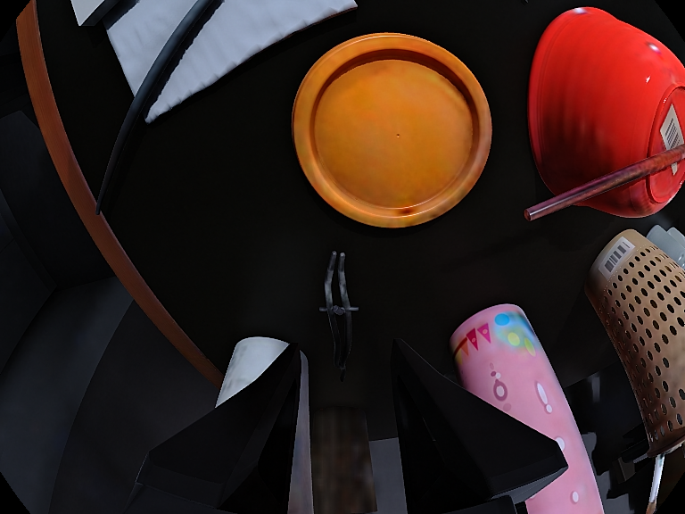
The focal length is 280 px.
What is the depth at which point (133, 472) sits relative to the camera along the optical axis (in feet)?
1.256

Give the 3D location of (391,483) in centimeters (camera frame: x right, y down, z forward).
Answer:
(8.3, 38.5, 36.0)

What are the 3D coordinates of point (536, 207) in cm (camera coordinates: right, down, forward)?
(5.4, -1.4, 6.3)

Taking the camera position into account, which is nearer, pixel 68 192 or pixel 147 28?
pixel 147 28

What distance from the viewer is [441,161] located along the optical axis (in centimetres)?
10.4

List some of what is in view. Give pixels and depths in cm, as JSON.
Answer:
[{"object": "thin dark rod", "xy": [131, 118], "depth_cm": 8.1}, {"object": "metal tweezers", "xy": [346, 311], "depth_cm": 15.6}]

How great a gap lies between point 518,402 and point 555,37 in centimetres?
17.8

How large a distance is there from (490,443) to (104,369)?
1.095 metres

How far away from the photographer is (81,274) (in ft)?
3.722

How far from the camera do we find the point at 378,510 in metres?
0.322

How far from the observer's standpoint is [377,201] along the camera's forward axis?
0.374ft

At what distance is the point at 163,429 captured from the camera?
1.589 feet

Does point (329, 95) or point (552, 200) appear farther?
point (329, 95)

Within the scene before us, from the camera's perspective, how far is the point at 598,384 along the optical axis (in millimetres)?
365

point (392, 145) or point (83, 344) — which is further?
point (83, 344)

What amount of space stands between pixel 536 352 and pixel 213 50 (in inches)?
8.75

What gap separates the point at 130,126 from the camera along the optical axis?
0.084 metres

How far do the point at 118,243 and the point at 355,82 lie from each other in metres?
0.153
